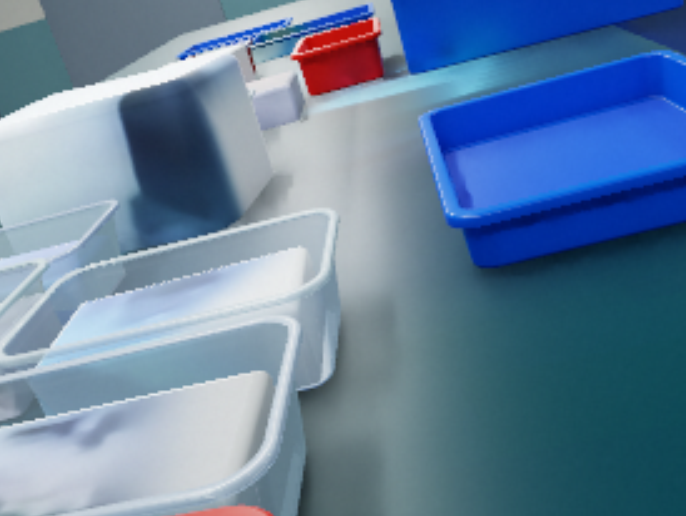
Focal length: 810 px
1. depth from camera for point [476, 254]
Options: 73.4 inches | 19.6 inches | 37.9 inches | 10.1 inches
19.6 inches
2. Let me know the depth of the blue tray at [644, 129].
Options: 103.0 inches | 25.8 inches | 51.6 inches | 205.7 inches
25.8 inches
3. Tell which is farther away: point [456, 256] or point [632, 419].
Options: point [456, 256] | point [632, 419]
point [456, 256]
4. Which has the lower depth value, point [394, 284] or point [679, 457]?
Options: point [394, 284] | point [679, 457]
point [679, 457]
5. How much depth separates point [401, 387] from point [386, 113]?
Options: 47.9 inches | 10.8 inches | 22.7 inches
22.7 inches
